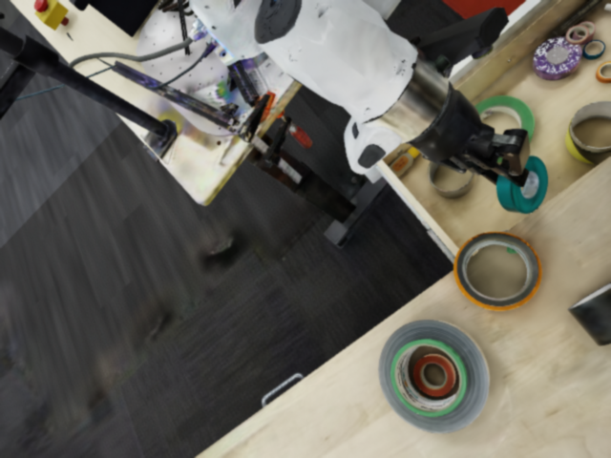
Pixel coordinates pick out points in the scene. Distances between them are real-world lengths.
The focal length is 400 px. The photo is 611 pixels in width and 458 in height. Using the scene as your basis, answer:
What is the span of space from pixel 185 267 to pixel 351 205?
0.912 metres

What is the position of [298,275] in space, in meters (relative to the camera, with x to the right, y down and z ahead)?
(-0.030, 0.193, 1.656)

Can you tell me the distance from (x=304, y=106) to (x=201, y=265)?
87.9 centimetres

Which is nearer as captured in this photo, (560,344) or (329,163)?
(560,344)

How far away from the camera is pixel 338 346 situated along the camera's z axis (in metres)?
1.525

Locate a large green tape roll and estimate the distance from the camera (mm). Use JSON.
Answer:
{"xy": [497, 104], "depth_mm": 722}

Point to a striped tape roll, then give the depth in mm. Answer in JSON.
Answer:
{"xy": [579, 148], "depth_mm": 637}

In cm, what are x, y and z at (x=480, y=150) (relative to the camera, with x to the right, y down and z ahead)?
(19.0, -8.5, 43.1)

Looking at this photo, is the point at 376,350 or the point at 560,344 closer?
the point at 560,344

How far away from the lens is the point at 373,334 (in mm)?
608

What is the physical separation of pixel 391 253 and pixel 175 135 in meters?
0.939

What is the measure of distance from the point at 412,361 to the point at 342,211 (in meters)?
0.906

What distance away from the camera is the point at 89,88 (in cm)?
68.4

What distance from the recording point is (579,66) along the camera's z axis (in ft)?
2.304

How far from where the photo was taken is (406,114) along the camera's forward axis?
0.371 metres

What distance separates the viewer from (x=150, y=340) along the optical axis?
1919 millimetres

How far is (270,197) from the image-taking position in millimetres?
1790

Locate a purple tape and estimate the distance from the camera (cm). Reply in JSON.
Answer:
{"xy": [551, 56], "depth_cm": 70.5}

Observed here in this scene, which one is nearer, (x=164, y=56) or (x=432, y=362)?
(x=432, y=362)

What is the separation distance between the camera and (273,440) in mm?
641
